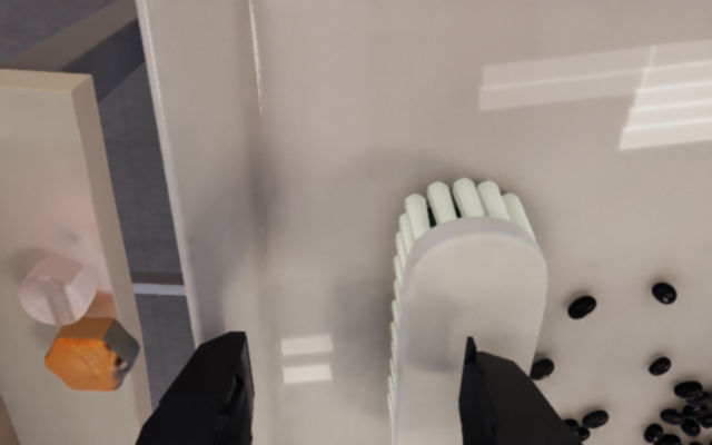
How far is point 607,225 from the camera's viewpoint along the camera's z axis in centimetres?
15.5

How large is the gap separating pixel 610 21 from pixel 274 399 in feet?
0.49

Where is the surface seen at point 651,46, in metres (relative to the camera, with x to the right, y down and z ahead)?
(0.069, -0.041, 0.129)

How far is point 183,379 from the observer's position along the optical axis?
4.55 inches

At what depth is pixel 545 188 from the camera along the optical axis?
0.15 m

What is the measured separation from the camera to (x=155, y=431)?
10.3 centimetres

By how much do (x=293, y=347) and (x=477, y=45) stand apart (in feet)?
0.35

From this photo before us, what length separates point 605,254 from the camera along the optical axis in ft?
0.53

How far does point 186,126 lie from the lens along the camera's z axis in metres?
0.11

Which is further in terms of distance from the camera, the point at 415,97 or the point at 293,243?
the point at 293,243

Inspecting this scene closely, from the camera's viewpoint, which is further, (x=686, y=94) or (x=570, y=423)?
(x=570, y=423)

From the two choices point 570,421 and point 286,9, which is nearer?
point 286,9

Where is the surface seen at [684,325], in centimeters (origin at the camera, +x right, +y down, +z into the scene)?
(10.4, 3.3, 17.6)

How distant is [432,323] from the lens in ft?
0.45

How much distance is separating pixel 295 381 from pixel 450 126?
0.329 feet

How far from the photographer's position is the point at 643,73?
133 mm

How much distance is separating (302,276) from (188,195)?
0.182 ft
